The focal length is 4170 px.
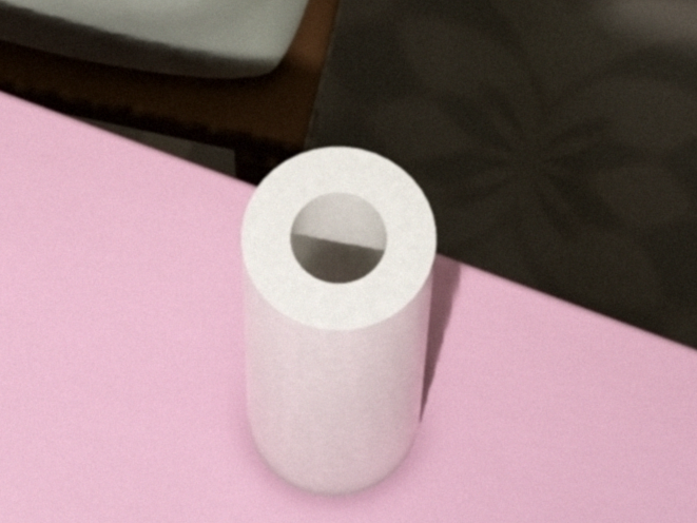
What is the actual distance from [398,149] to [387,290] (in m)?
0.996

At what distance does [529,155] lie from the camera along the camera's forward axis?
244.2 centimetres

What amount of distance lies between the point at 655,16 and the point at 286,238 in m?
1.047

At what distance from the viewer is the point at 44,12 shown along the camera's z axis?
1885 mm

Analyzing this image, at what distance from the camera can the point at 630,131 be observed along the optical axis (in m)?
2.448

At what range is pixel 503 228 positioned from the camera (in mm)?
2427

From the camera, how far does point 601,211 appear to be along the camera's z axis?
243.1 centimetres

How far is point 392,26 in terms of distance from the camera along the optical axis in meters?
2.468

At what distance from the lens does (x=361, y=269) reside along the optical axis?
1.530 metres

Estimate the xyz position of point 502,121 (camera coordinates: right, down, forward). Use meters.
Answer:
(0.090, -0.082, 2.449)

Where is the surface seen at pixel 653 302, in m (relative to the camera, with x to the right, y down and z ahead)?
(0.176, 0.024, 2.413)

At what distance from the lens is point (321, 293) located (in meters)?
1.448

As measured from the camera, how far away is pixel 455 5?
2473 mm

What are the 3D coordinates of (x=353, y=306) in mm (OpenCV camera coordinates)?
(2, 16, 1447)

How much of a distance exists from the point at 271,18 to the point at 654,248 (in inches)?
21.44
